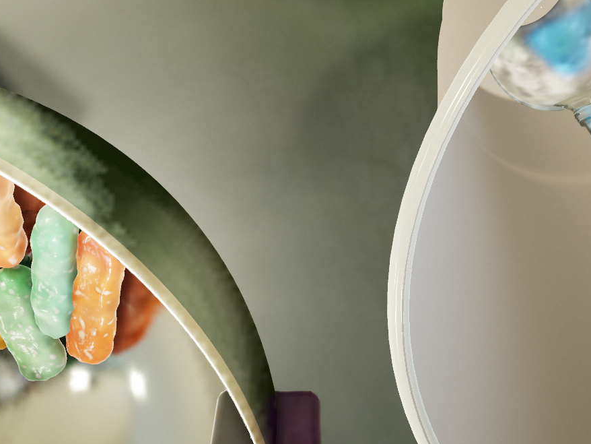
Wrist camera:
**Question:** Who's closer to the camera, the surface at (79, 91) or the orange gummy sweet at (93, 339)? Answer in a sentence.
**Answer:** Pretty sure it's the orange gummy sweet at (93, 339).

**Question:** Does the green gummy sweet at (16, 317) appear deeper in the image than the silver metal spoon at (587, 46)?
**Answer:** no

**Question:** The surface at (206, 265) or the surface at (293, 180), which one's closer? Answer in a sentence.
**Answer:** The surface at (206, 265) sits closer.

